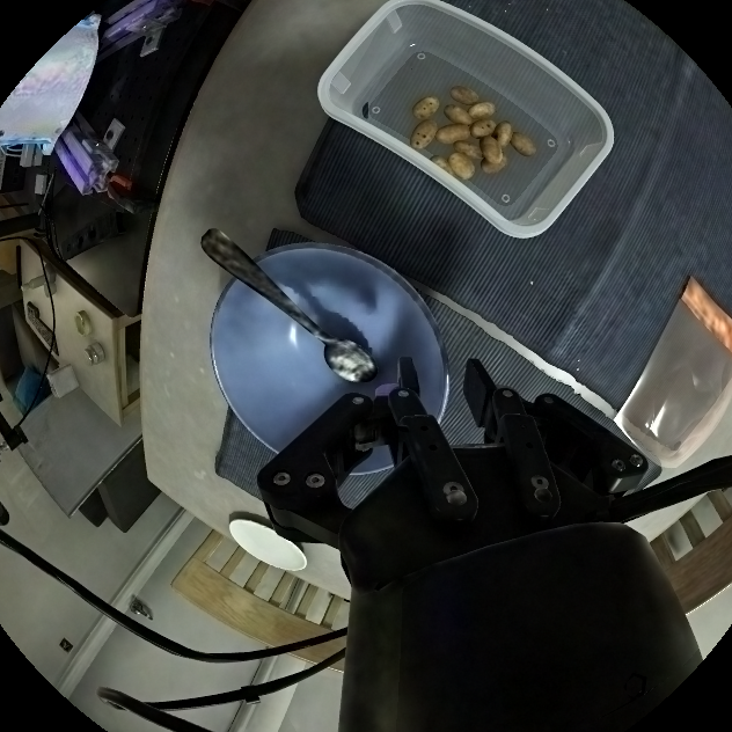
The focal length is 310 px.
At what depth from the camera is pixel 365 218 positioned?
0.647ft

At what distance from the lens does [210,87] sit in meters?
0.167

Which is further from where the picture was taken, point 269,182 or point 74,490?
point 74,490

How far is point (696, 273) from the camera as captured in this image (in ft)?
0.452

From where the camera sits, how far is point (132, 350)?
56.39 inches

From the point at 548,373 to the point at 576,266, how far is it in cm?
8.5

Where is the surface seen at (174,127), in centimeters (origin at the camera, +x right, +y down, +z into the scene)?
(-19.8, -24.6, 20.8)

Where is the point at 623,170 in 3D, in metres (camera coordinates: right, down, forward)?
(0.181, -0.137, 0.131)

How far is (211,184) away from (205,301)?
0.359 ft

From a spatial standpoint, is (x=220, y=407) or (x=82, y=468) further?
(x=82, y=468)

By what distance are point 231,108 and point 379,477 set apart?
37.1cm

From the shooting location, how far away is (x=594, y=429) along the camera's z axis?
0.312 ft

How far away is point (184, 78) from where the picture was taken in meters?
0.179

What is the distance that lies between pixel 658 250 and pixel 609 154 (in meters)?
0.080

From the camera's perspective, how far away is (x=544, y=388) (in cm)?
21.7

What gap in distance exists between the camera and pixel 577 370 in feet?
0.663
